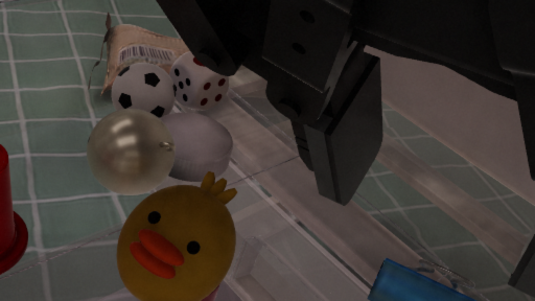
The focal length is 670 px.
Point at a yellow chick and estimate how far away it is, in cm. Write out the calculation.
Location: (195, 257)
Edge pixels: (119, 236), (235, 236)
Size in pixels = 235 − 119 = 116 px
Real size ≈ 3.2 cm
Distance = focal length × real size ÷ size in pixels = 670 × 3.2 ÷ 116 = 18.5 cm
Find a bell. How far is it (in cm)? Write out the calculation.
Location: (143, 151)
Edge pixels: (86, 152), (175, 152)
Size in pixels = 175 − 86 = 89 px
Real size ≈ 2.8 cm
Distance = focal length × real size ÷ size in pixels = 670 × 2.8 ÷ 89 = 21.1 cm
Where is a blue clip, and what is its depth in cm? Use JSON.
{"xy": [403, 284], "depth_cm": 20.4}
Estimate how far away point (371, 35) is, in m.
0.10
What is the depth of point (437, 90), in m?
0.19
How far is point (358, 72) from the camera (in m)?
0.14
